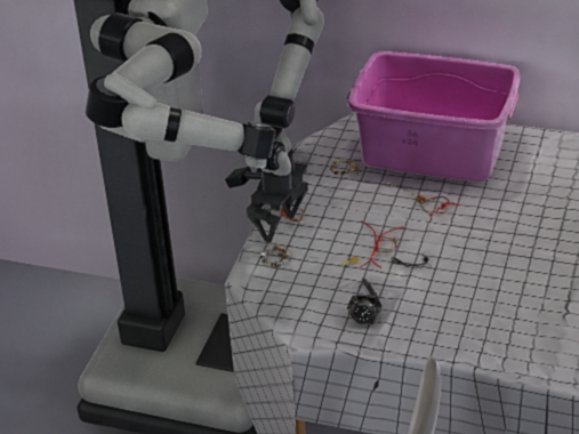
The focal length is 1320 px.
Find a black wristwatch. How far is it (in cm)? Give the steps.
Pixel: (360, 306)
Edges: (352, 295), (381, 311)
Span in the image = √((381 − 352)² + (311 − 295)²) = 33 px
Real span ≈ 6.5 cm
Distance from the camera = focal length × real span / span in the image = 1320 × 6.5 / 33 = 260.0 cm
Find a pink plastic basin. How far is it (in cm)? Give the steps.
Pixel: (448, 127)
Edges: (347, 104), (505, 125)
Span in the image = √((505 − 347)² + (125 − 104)²) = 159 px
Real span ≈ 35.2 cm
Distance from the camera = focal length × real span / span in the image = 1320 × 35.2 / 159 = 292.2 cm
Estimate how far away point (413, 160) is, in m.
3.008
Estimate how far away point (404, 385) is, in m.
2.627
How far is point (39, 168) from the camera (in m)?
3.803
